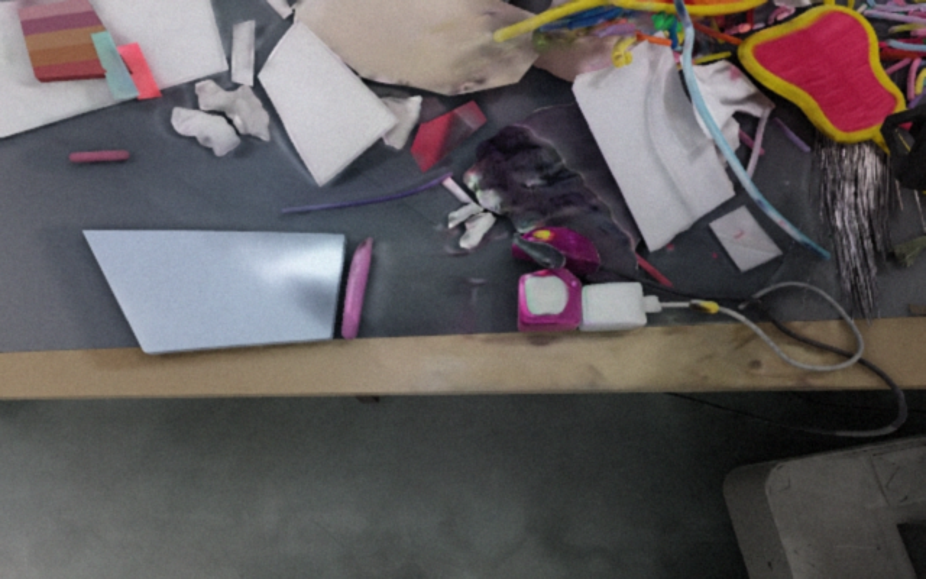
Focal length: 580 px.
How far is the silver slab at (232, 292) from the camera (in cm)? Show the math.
Actual span ≈ 22.6 cm
Opposite edges: (114, 292), (338, 292)
Span in pixels = 338 - 114 = 224 px
Depth = focal length × actual span / span in pixels = 580 × 22.6 / 224 = 58.5 cm
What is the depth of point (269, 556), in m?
1.188
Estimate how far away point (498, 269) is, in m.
0.580
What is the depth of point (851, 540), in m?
0.931
